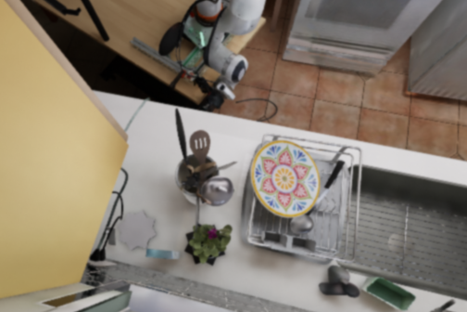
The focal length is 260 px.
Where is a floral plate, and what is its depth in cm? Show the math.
Location: (290, 178)
Edges: (267, 143), (302, 214)
Span in the image = √((302 - 267)² + (214 - 143)²) = 79 px
Actual span ≈ 26.2 cm
Distance = focal length × actual span / span in the image = 260 × 26.2 / 79 = 86.2 cm
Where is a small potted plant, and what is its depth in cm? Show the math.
Location: (212, 243)
Edges: (189, 243), (227, 244)
Span in the image = √((227 - 189)² + (244 - 243)²) = 38 px
Actual span ≈ 12.0 cm
Distance = focal length × actual span / span in the image = 260 × 12.0 / 38 = 82.1 cm
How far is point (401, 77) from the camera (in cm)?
209.8
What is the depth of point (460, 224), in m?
1.117
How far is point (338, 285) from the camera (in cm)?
81.3
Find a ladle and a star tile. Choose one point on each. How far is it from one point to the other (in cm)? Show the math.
Ladle: pixel (214, 188), depth ≈ 65.7 cm
Star tile: pixel (141, 233), depth ≈ 93.2 cm
Offset in the image plane ≈ 30.5 cm
Depth offset = 93.2 - 65.7 = 27.5 cm
Straight-line distance = √(offset in the image plane² + depth offset²) = √(30.5² + 27.5²) = 41.1 cm
